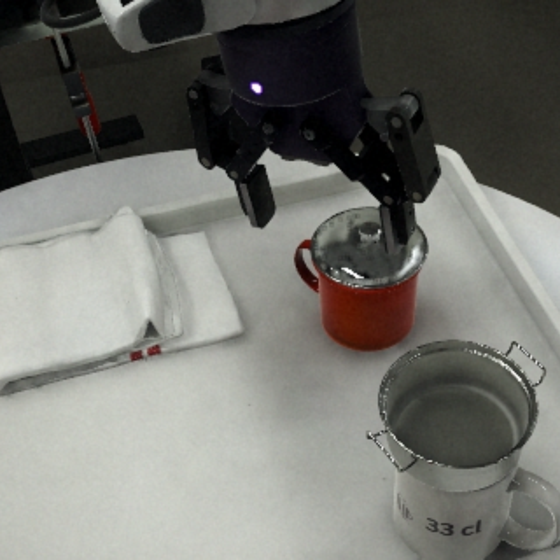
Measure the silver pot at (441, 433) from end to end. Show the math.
Real size ≈ 9.9 cm
Edge pixels: (379, 385), (531, 432)
Size in the image = √((531 − 379)² + (432 − 385)²) = 159 px
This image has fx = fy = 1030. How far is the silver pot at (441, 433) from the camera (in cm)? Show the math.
Depth = focal length × real size ÷ size in the image = 1030 × 9.9 ÷ 159 = 64.1 cm
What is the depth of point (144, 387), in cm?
82.7
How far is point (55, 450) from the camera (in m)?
0.785
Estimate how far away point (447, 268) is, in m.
0.921
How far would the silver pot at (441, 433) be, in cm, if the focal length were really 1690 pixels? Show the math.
Depth = focal length × real size ÷ size in the image = 1690 × 9.9 ÷ 159 = 105.2 cm
